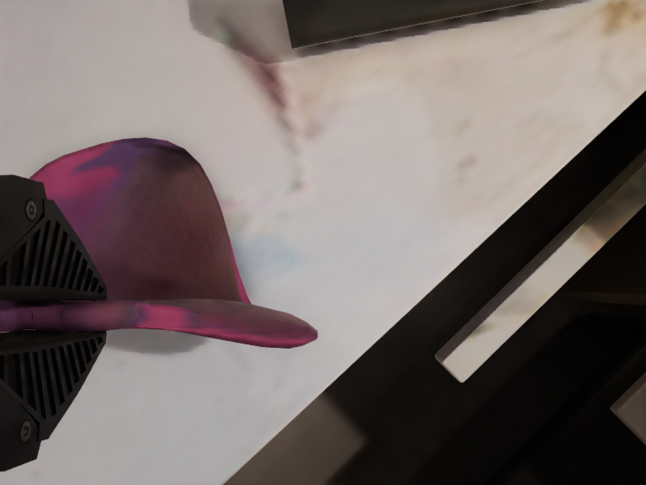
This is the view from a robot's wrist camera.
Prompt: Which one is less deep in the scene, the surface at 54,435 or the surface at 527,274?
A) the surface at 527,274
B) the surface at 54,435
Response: B)

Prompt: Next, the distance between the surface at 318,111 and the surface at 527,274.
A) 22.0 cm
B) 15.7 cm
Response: A)

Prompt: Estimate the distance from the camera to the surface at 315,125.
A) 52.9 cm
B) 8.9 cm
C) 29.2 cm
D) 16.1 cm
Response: C)

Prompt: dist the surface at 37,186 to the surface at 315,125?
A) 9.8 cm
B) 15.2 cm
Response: B)

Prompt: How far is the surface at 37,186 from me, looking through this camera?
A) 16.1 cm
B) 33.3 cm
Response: A)

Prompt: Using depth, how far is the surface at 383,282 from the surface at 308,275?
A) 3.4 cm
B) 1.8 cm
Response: A)

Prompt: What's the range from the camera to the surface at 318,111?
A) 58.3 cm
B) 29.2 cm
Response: B)

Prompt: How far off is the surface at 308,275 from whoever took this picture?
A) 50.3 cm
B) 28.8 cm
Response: B)

